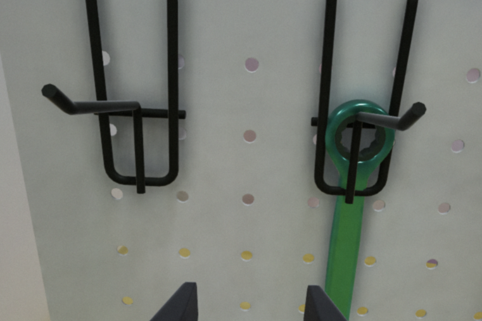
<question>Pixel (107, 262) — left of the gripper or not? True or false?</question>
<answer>true</answer>
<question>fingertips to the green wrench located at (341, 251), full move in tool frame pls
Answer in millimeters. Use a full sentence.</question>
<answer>You'd move 34 mm to the right, 28 mm down and 54 mm forward.</answer>
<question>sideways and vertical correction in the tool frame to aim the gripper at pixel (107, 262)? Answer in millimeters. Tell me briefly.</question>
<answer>Shift 63 mm to the left and 38 mm down.</answer>
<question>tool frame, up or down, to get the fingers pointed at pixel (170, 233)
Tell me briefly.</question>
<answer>It's down.</answer>
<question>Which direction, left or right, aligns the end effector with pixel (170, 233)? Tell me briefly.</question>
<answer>Confirmed: left.</answer>
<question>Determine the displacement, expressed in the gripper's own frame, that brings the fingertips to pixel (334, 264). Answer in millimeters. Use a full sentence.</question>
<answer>Move the gripper 32 mm to the right, 34 mm down and 54 mm forward.</answer>
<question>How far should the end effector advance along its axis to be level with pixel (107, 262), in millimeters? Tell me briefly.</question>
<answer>61 mm in the pointing direction.</answer>
